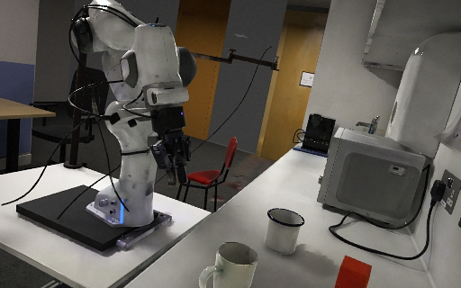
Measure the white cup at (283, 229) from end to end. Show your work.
True size: about 11.4 cm
Edge pixels: (279, 253), (287, 209)
Apparent size = sqrt((287 - 279)^2 + (253 - 209)^2) = 45 px
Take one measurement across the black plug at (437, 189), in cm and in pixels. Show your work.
True size: about 7.4 cm
Edge pixels: (432, 206), (441, 181)
Apparent size = sqrt((441 - 432)^2 + (206 - 181)^2) = 27 px
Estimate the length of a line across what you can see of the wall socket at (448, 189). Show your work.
True size: about 8.5 cm
Edge pixels: (443, 206), (454, 175)
Apparent size = sqrt((454 - 443)^2 + (206 - 175)^2) = 33 px
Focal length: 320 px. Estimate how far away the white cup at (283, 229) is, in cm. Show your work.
Distance from the camera = focal length * true size / apparent size = 320 * 11.4 / 45 = 81.1 cm
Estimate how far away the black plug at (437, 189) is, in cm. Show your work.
Distance from the camera = focal length * true size / apparent size = 320 * 7.4 / 27 = 87.7 cm
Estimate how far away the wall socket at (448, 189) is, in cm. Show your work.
Distance from the camera = focal length * true size / apparent size = 320 * 8.5 / 33 = 82.4 cm
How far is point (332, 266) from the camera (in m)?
0.750
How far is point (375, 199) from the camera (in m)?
1.046
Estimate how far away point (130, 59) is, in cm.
68.9
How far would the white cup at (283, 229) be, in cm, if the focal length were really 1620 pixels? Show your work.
Distance from the camera = focal length * true size / apparent size = 1620 * 11.4 / 45 = 410.4 cm
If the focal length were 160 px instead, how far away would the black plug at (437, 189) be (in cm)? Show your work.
Distance from the camera = focal length * true size / apparent size = 160 * 7.4 / 27 = 43.9 cm
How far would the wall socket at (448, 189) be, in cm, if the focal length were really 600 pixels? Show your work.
Distance from the camera = focal length * true size / apparent size = 600 * 8.5 / 33 = 154.5 cm
